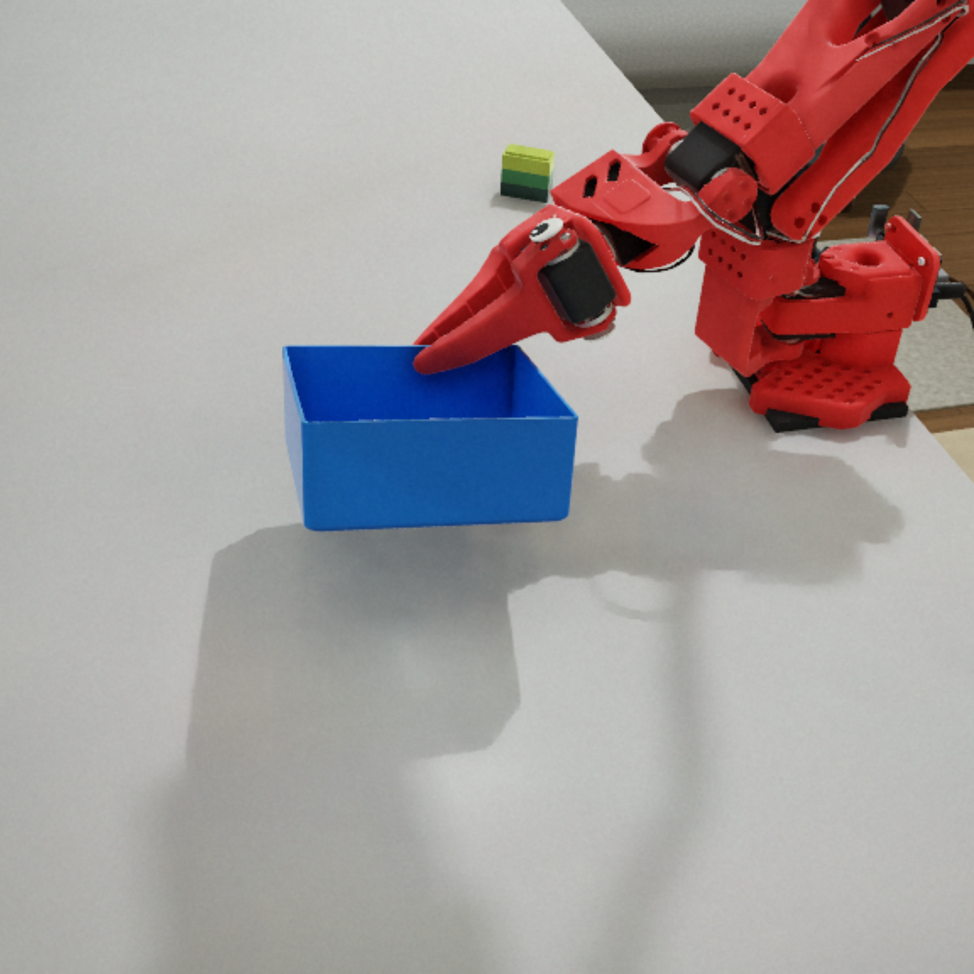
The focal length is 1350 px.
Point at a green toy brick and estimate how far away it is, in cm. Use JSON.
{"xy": [533, 166], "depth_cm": 87.0}
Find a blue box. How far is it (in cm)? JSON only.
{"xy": [481, 443], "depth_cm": 52.5}
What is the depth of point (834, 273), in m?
0.707
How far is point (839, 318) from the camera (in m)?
0.713
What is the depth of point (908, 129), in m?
0.647
